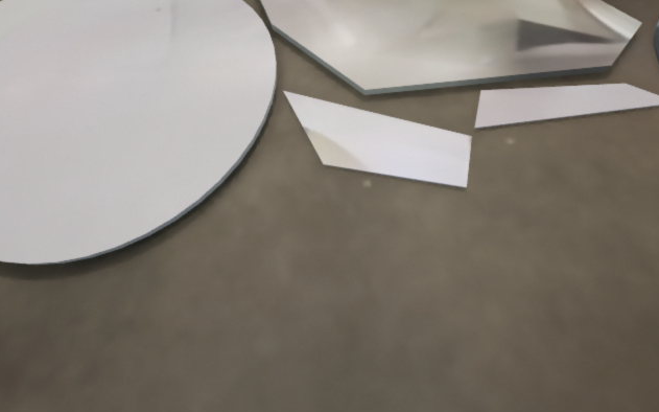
<question>Is the white offcut near (499, 101) out past 0.3 meters from the camera?</question>
<answer>No.</answer>
<question>please estimate depth for the white disk near (141, 126)
Measure in m.</question>
<answer>Approximately 0.153 meters.</answer>
<question>Estimate the distance from the camera to the spot at (427, 74). Measure in m.</question>
<answer>Approximately 0.151 meters.</answer>
<question>the depth at the spot at (8, 2)? Measure in m.</question>
<answer>Approximately 0.209 meters.</answer>
<question>Could you estimate how far the spot at (104, 109) is from the camera? Measure in m.</question>
<answer>Approximately 0.159 meters.</answer>
<question>How far into the scene is the spot at (70, 201), counting from the camera? Measure in m.</question>
<answer>Approximately 0.140 meters.</answer>
<question>The white disk near (141, 126) is how far from the white offcut near (499, 101)? Measure in m.</question>
<answer>Approximately 0.191 meters.</answer>
